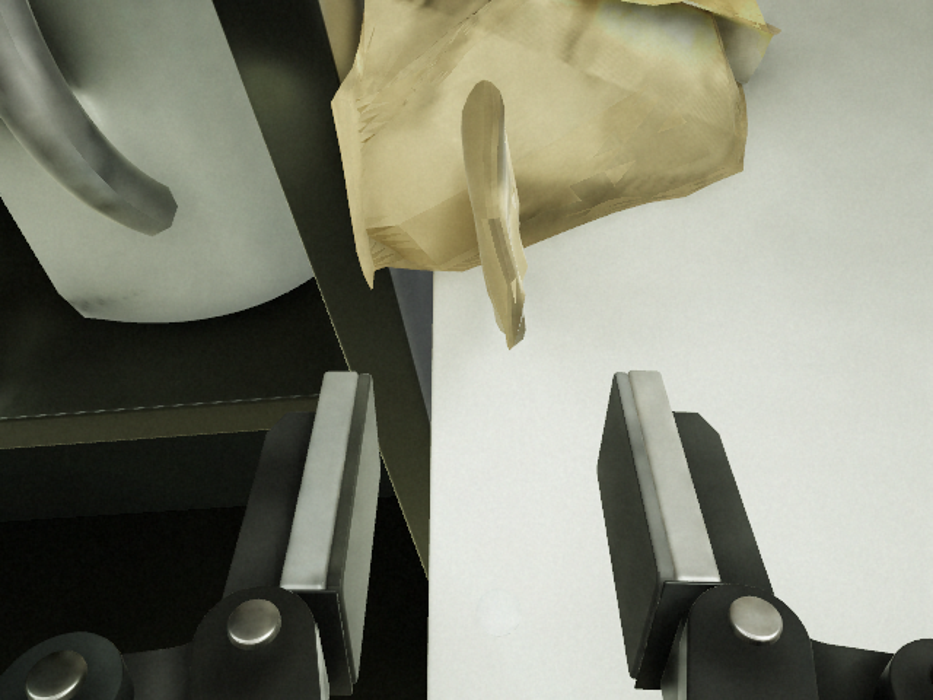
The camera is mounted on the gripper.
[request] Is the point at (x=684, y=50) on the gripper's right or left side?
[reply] Looks like right.
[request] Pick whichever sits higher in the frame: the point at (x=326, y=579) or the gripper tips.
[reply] In the frame, the gripper tips appear higher than the point at (x=326, y=579).
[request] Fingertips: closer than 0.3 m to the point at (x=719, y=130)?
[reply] Yes
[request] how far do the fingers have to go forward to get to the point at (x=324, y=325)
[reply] 22.6 cm forward.
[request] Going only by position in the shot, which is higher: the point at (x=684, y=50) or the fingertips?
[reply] The point at (x=684, y=50) is higher in the shot.
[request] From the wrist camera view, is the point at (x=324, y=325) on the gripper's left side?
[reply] Yes
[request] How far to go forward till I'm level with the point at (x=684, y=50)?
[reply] The point at (x=684, y=50) is 18.4 cm ahead.
